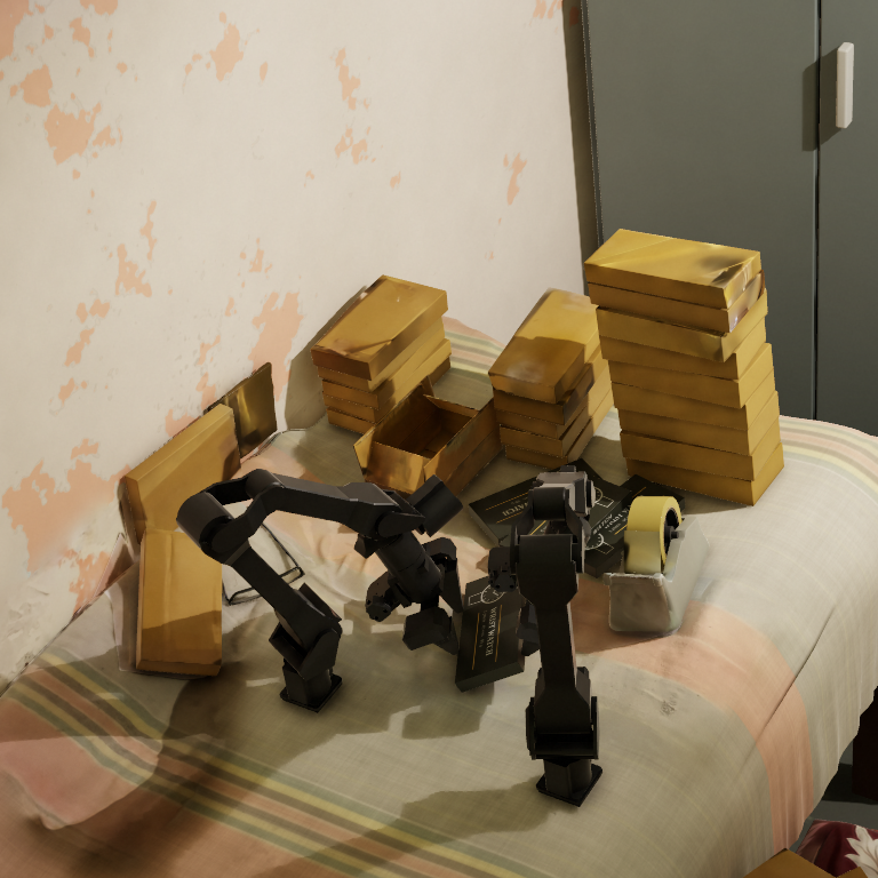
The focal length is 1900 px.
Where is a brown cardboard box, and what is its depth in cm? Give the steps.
Pixel: (167, 593)
Endpoints: (138, 600), (221, 603)
Size in pixels = sqrt((221 - 138)**2 + (603 - 600)**2) = 83 px
Physical size ~ 11.6 cm
Depth = focal length * physical size / size in pixels = 1900 * 11.6 / 83 = 265.5 cm
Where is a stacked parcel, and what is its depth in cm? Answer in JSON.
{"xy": [591, 366], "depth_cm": 289.2}
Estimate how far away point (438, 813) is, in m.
2.407
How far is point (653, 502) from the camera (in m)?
2.631
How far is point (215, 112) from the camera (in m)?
2.690
